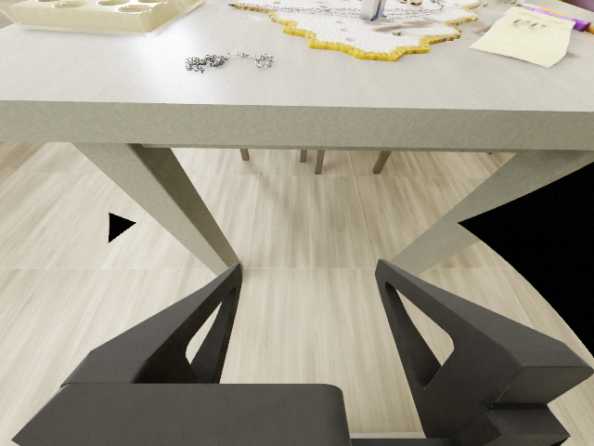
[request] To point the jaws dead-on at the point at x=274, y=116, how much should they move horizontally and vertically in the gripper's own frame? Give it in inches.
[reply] left: 1.1, then up: 3.4
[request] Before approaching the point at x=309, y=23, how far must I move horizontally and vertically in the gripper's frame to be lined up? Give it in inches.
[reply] right: 0.4, then up: 7.9
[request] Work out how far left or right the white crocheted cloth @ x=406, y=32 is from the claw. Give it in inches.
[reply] right: 5.8
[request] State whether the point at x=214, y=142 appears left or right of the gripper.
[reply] left
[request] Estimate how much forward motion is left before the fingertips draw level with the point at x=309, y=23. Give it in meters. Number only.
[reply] 0.292
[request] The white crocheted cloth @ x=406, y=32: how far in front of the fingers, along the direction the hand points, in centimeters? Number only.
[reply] 27.3
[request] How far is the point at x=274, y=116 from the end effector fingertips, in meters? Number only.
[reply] 0.139
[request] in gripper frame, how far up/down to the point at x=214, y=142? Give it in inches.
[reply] up: 2.4
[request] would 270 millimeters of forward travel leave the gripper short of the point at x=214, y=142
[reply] No.
